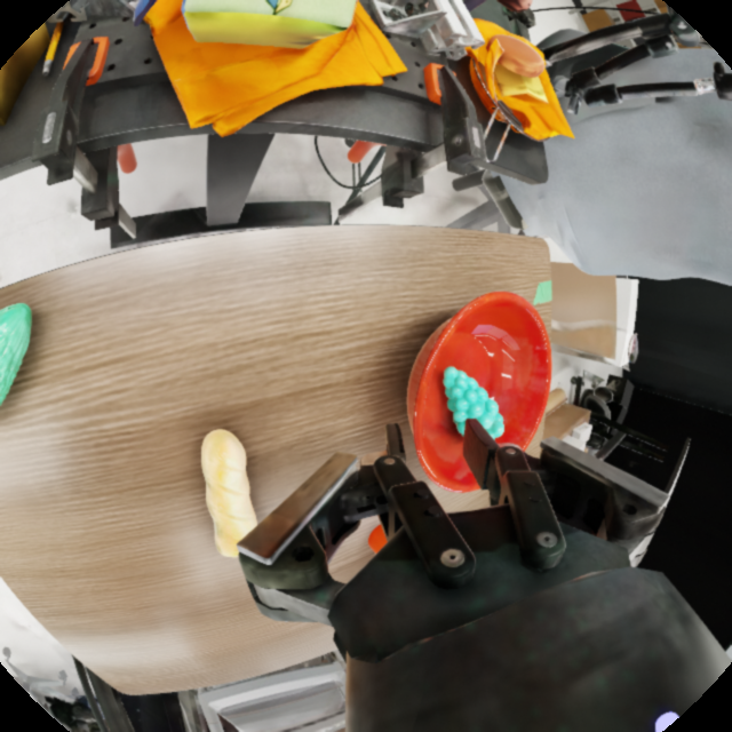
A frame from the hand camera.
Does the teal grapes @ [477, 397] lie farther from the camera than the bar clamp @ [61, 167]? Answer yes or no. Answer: Yes
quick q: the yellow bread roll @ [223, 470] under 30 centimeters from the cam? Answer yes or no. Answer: Yes
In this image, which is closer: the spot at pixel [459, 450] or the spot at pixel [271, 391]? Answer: The spot at pixel [271, 391]
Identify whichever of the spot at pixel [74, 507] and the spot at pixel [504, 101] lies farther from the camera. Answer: The spot at pixel [504, 101]
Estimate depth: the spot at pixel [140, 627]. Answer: 17.6 centimeters
